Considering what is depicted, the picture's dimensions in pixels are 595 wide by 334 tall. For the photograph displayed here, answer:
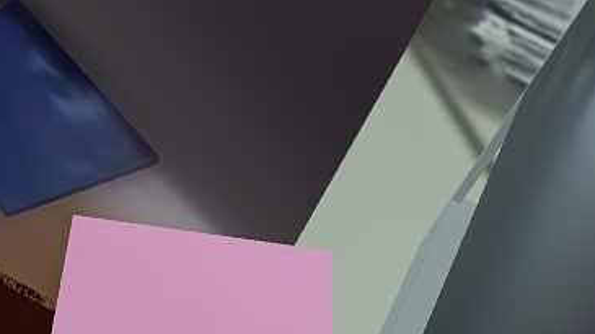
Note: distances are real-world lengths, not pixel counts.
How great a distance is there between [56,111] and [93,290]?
4.41 inches

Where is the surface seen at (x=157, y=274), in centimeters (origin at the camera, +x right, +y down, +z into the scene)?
(-7.2, 5.5, 45.3)

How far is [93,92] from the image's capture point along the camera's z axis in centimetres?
50.8

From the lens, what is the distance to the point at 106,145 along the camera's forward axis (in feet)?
1.601

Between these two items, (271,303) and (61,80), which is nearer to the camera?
(271,303)

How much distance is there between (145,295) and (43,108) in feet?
0.415

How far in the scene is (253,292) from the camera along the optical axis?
460mm

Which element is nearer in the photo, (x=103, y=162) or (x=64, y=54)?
(x=103, y=162)

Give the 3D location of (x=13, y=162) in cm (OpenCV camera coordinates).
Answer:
(-15.0, -0.3, 46.7)

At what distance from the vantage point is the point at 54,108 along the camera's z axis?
1.621 ft

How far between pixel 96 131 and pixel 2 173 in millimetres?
58

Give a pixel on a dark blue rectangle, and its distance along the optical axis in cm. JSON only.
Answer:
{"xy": [4, 64], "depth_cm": 50.4}

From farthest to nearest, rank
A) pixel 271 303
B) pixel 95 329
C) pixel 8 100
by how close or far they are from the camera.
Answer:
1. pixel 8 100
2. pixel 271 303
3. pixel 95 329

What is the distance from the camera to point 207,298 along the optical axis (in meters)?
0.451

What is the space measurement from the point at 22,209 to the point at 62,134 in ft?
0.170

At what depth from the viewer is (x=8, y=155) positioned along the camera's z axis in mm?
469

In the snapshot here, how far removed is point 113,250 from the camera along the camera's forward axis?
1.493 feet

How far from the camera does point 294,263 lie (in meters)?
0.477
